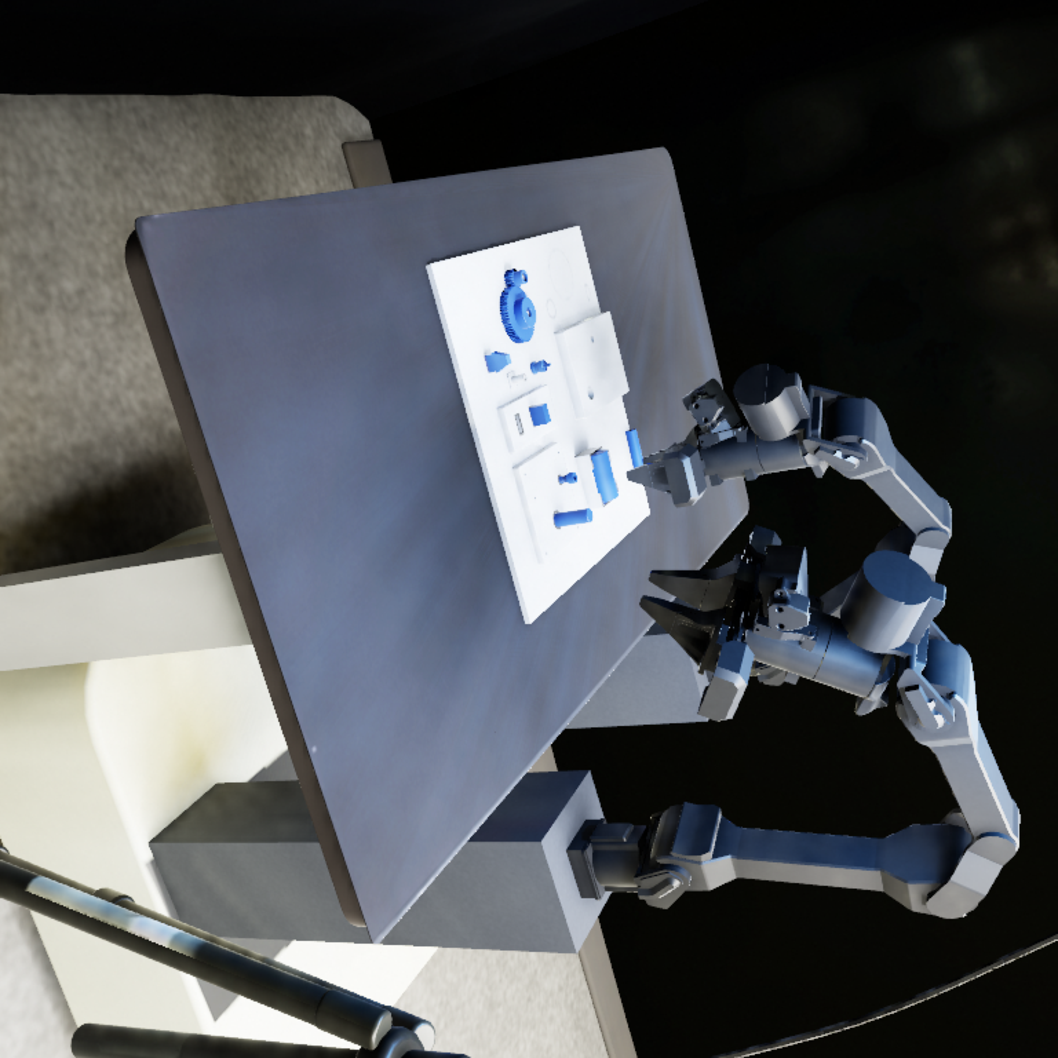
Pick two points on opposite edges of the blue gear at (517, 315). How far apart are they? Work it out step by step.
True span ≈ 6.4 cm
Edges: (514, 285), (521, 342)
Span in the image = √((521 − 514)² + (342 − 285)²) = 57 px
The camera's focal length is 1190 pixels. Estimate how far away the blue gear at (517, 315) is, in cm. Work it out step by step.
Depth = focal length × true span / span in the image = 1190 × 6.4 / 57 = 133.6 cm
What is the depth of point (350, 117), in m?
2.647
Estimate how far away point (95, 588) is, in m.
1.034
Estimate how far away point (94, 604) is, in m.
1.041
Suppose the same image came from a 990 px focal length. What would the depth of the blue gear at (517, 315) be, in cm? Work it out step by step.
Depth = focal length × true span / span in the image = 990 × 6.4 / 57 = 111.2 cm
